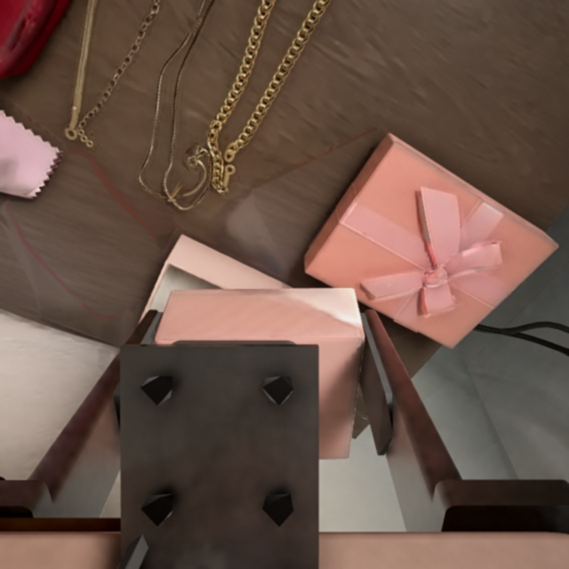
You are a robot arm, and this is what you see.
How wide is the peach gift box at [444, 283] where the fingers would close on it? Tell me briefly. -> Looks like 0.093 m.
For the log: distance between the thin gold necklace at [198, 28] and the peach gift box at [444, 283]? Tell me briefly. -> Somewhere around 0.152 m.
